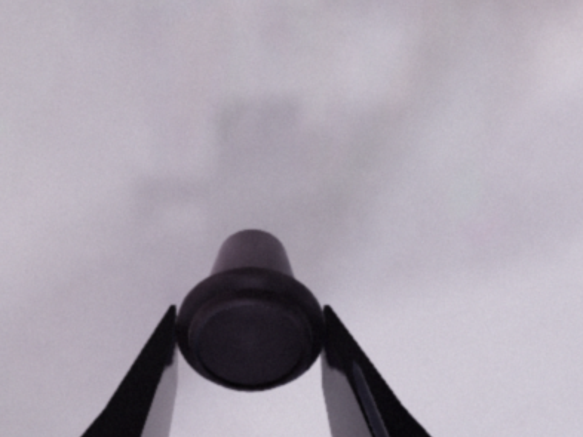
camera to the spot at pixel (359, 39) distance pls
0.169 m.
How far does the spot at pixel (313, 225) lie from the point of view of this shot?
0.199 m.
Work out how far the spot at pixel (318, 31) is from the camera's viewpoint.
0.167 m.
0.06 m: is the spot at pixel (208, 317) farther than that from the camera? Write 1 for yes and 0 for no.
1
Tell me the distance between the spot at pixel (313, 225) and the spot at pixel (8, 135).
0.118 m.
What is the distance between the camera and the spot at pixel (8, 135)?
0.170 m.
I'm wondering how far the spot at pixel (359, 39) is from the spot at pixel (465, 95).
0.043 m.
Guess how far the spot at pixel (465, 95) is from the lens.
0.180 m.
